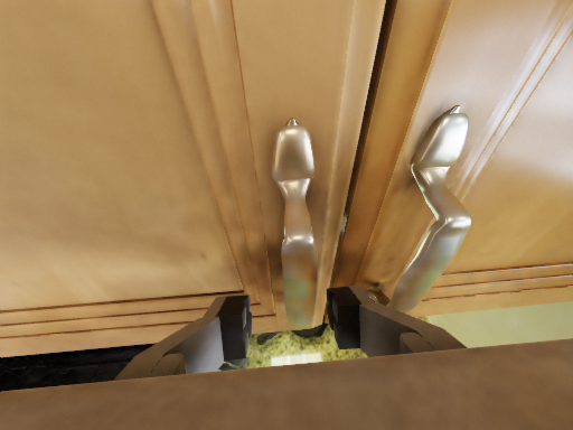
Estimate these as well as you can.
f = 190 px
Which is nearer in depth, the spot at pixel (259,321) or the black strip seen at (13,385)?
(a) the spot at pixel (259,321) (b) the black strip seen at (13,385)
a
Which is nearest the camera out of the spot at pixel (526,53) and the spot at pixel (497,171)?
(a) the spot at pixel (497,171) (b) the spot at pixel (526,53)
b
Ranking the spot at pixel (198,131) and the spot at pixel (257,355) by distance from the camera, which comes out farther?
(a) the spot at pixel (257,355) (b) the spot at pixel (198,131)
a
